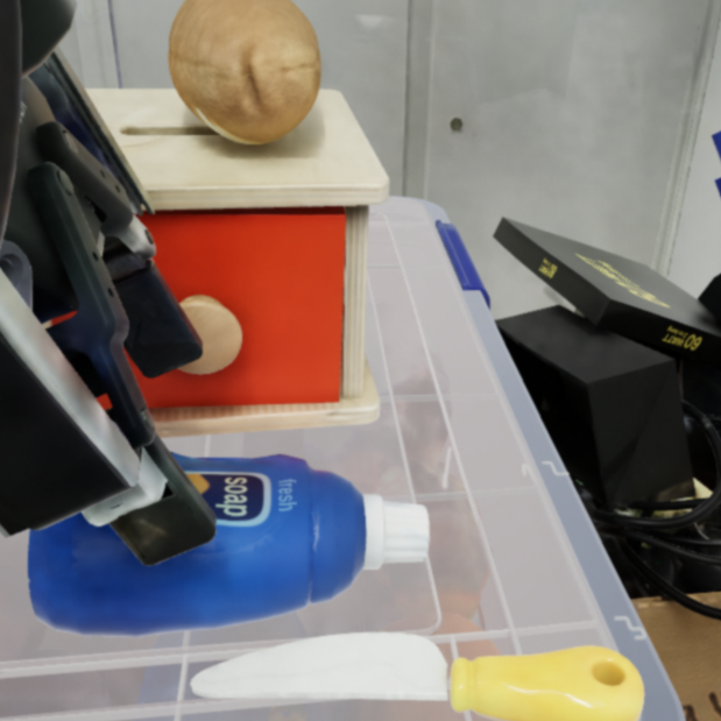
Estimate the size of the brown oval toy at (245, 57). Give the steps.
Physical span ≈ 5.8 cm
Edges: (192, 111), (296, 7)
Span in pixels = sqrt((296 - 192)^2 + (111 - 7)^2) = 147 px
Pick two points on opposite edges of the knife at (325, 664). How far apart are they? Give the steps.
Physical span ≈ 6.9 cm
Edges: (220, 663), (447, 667)
Span in pixels = sqrt((447 - 220)^2 + (667 - 663)^2) = 227 px
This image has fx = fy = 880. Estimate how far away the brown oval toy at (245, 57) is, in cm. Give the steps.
Depth = focal length * physical span / span in pixels = 880 * 5.8 / 147 = 34.7 cm
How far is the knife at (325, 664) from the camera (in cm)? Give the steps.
Depth = focal length * physical span / span in pixels = 880 * 6.9 / 227 = 26.7 cm
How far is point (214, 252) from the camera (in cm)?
33.8
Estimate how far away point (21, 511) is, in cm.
17.9
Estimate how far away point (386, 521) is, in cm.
28.8
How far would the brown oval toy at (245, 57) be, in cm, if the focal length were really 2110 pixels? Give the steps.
Depth = focal length * physical span / span in pixels = 2110 * 5.8 / 147 = 83.3 cm
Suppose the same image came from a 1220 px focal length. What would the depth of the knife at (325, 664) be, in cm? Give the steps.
Depth = focal length * physical span / span in pixels = 1220 * 6.9 / 227 = 37.1 cm
